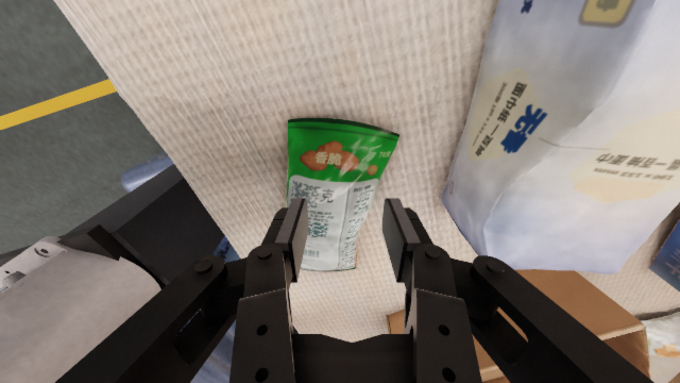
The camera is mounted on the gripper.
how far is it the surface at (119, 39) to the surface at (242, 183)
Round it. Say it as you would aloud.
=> fifteen centimetres
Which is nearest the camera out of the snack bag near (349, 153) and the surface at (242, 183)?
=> the snack bag near (349, 153)
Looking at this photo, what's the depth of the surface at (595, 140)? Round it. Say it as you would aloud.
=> thirteen centimetres
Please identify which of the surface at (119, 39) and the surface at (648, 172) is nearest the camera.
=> the surface at (648, 172)
